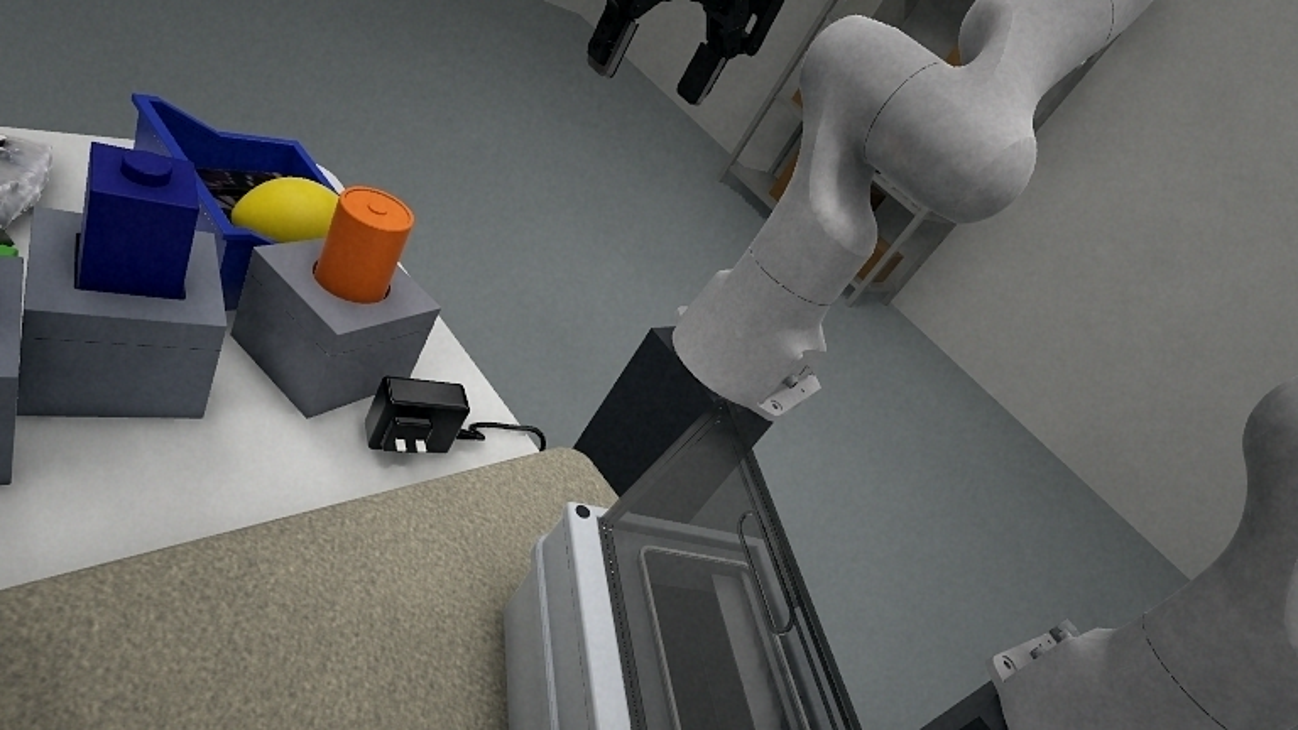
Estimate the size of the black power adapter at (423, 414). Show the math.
Physical span ≈ 7.1 cm
Edges: (367, 414), (469, 414)
Span in pixels = 469 − 367 = 102 px
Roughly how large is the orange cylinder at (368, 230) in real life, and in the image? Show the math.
Physical span ≈ 7.9 cm
Edges: (346, 300), (382, 191)
Span in pixels = √((382 − 346)² + (300 − 191)²) = 115 px
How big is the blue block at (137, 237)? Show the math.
Physical span ≈ 8.1 cm
Edges: (131, 295), (147, 152)
Span in pixels = √((147 − 131)² + (295 − 152)²) = 144 px
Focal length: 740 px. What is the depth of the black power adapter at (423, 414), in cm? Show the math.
Distance from the camera = focal length × physical span / span in pixels = 740 × 7.1 / 102 = 51.5 cm
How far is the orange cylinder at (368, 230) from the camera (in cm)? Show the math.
Distance from the camera = focal length × physical span / span in pixels = 740 × 7.9 / 115 = 50.8 cm
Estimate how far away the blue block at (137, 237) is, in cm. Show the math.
Distance from the camera = focal length × physical span / span in pixels = 740 × 8.1 / 144 = 41.6 cm
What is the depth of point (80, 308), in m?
0.391
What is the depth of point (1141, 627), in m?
0.600
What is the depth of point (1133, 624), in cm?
61.5
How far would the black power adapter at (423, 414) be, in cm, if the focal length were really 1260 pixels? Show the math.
Distance from the camera = focal length × physical span / span in pixels = 1260 × 7.1 / 102 = 87.7 cm
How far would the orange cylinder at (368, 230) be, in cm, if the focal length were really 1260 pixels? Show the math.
Distance from the camera = focal length × physical span / span in pixels = 1260 × 7.9 / 115 = 86.6 cm
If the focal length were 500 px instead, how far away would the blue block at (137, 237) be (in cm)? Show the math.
Distance from the camera = focal length × physical span / span in pixels = 500 × 8.1 / 144 = 28.1 cm
